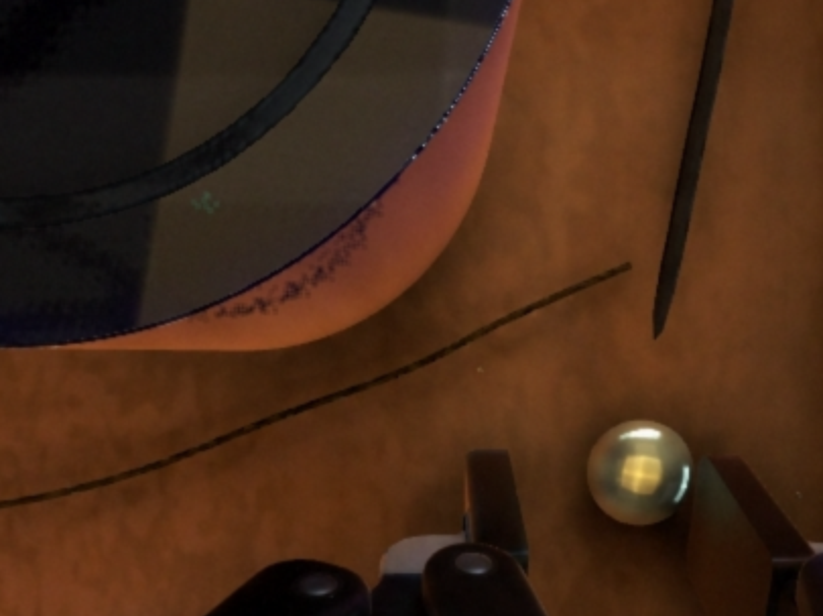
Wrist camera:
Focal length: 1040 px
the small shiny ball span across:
17 millimetres.
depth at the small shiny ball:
165 millimetres.
